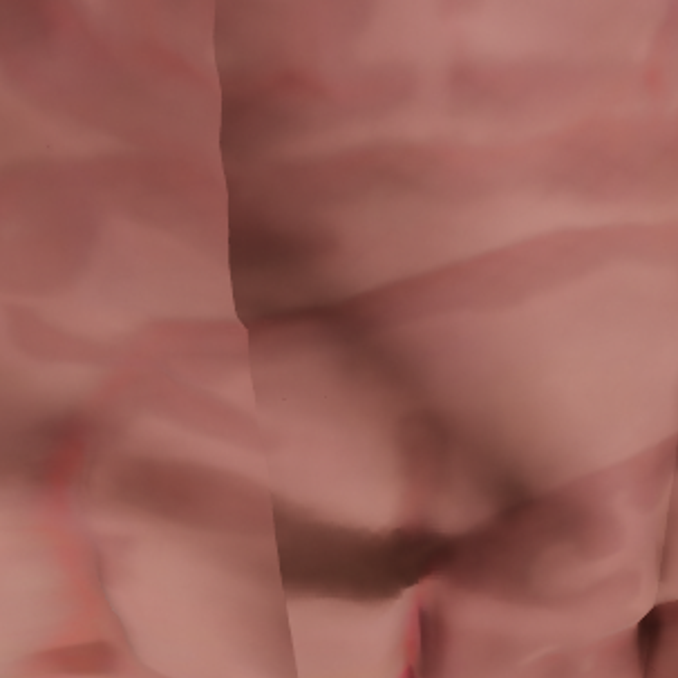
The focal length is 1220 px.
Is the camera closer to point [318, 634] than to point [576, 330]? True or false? false
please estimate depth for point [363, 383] 107 mm
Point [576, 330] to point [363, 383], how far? 19 mm
